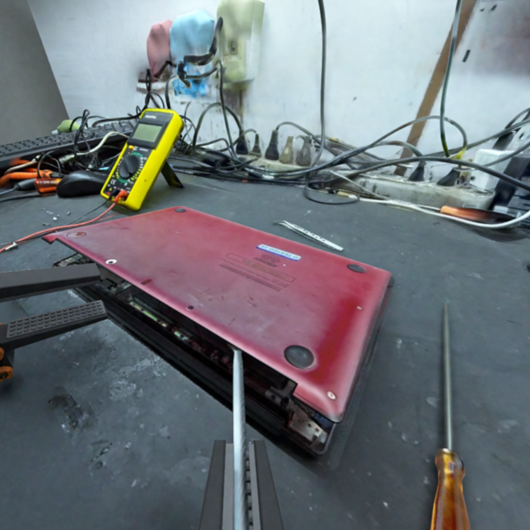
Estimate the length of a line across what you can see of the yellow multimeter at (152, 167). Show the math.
Real span ~ 19.2 cm
Opposite edges: (130, 210), (180, 116)
Apparent span = sqrt((180 - 130)**2 + (210 - 116)**2) = 106 px
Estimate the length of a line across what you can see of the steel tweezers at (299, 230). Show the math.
Real span ~ 11.7 cm
Opposite edges: (274, 220), (343, 248)
Apparent span = sqrt((343 - 274)**2 + (248 - 220)**2) = 74 px
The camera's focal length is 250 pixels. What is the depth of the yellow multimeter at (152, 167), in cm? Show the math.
Depth = focal length * real span / apparent span = 250 * 19.2 / 106 = 45.3 cm
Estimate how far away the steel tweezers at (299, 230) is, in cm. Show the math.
Depth = focal length * real span / apparent span = 250 * 11.7 / 74 = 39.5 cm
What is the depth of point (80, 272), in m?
0.188
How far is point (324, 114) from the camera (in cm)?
54.1
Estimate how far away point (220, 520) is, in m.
0.071
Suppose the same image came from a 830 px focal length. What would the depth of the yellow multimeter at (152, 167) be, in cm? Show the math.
Depth = focal length * real span / apparent span = 830 * 19.2 / 106 = 150.3 cm
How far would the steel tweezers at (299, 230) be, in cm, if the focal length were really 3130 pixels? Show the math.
Depth = focal length * real span / apparent span = 3130 * 11.7 / 74 = 494.9 cm
